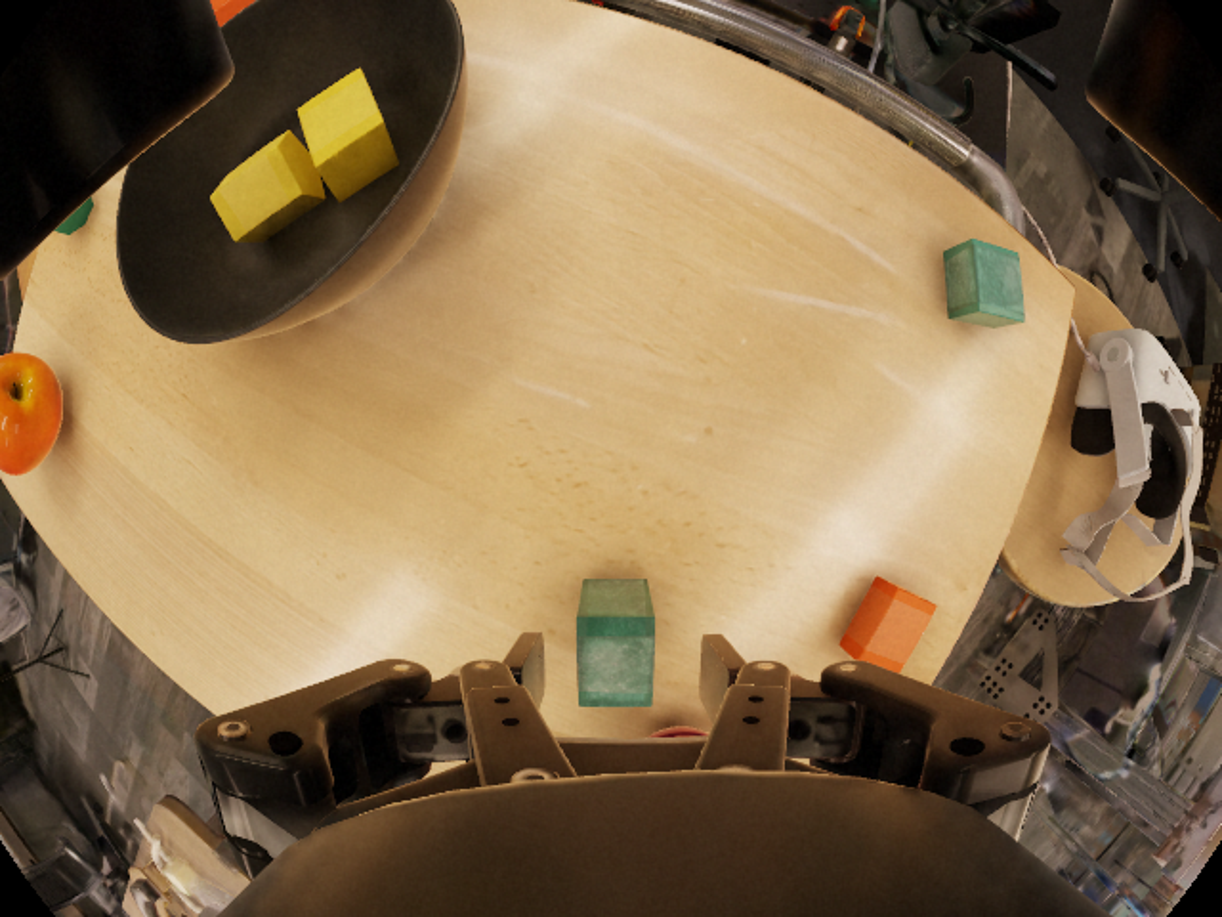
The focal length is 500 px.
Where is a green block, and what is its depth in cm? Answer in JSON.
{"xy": [623, 631], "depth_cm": 15.9}
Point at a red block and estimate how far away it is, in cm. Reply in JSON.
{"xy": [886, 621], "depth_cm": 18.1}
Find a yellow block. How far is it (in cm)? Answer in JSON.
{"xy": [293, 190], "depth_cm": 15.5}
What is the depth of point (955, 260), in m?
0.175
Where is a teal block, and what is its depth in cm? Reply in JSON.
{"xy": [997, 289], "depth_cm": 16.3}
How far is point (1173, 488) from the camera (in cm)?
24.3
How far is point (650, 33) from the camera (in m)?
0.176
